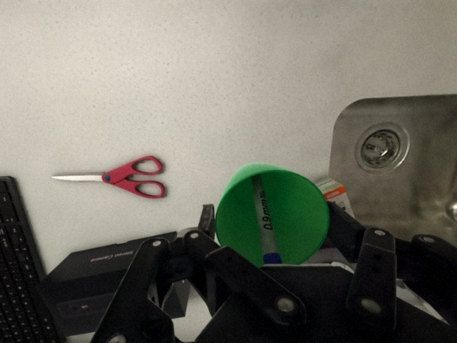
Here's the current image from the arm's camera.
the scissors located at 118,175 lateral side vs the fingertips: left
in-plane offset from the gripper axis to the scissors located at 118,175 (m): 0.196 to the left; 0.022 down
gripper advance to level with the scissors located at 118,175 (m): 0.156
